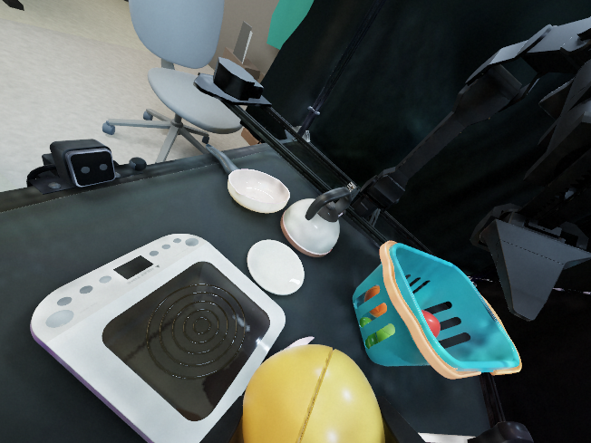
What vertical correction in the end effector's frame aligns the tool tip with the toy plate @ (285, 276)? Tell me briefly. Go 0.032 m down.
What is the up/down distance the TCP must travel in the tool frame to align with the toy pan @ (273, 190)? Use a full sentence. On the wrist cam picture, the toy pan @ (273, 190) is away from where the fingers aim, vertically, by 0.111 m up.
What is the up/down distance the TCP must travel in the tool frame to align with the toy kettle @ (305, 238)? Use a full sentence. On the wrist cam picture, the toy kettle @ (305, 238) is away from where the fingers aim, vertically, by 0.022 m up.
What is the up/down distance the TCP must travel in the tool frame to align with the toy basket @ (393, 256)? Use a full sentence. On the wrist cam picture, the toy basket @ (393, 256) is away from where the fingers aim, vertically, by 0.009 m up.
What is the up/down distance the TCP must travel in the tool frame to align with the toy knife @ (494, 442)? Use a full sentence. On the wrist cam picture, the toy knife @ (494, 442) is away from where the fingers aim, vertically, by 0.095 m down.
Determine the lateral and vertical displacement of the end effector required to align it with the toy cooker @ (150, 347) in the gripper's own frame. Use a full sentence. It's 0.131 m to the left and 0.037 m down in the gripper's frame.
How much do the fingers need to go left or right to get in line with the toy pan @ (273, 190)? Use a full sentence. To be in line with the toy pan @ (273, 190), the fingertips should slide 0.067 m to the left.
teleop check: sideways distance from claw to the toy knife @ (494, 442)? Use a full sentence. The off-center distance of the toy knife @ (494, 442) from the gripper centerline is 0.143 m to the right.
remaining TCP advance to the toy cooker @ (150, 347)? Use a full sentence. In the pointing direction, the distance still to close between the jaws and the toy cooker @ (150, 347) is 0.090 m.
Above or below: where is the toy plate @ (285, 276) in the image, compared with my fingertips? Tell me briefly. In the image, the toy plate @ (285, 276) is above the fingertips.
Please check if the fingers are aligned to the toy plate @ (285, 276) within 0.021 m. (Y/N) N
